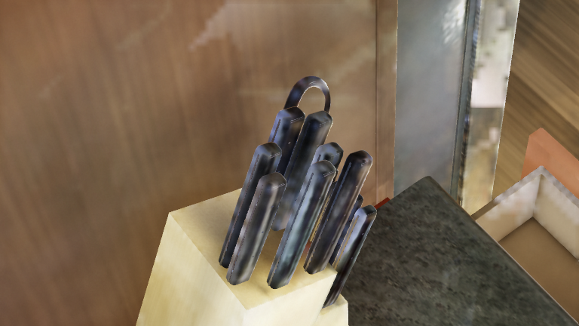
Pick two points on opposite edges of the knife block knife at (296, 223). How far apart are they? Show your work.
Actual size ≈ 1.9 cm
Edges: (288, 220), (312, 229)
Size in pixels = √((312 - 288)² + (229 - 220)²) = 26 px
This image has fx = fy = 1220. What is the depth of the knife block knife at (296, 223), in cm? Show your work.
Distance from the camera = focal length · actual size / size in pixels = 1220 · 1.9 / 26 = 89.2 cm
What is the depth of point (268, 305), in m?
0.917
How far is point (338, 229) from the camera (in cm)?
91.4
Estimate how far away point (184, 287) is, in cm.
96.3
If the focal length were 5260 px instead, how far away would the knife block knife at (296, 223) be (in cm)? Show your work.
Distance from the camera = focal length · actual size / size in pixels = 5260 · 1.9 / 26 = 384.4 cm
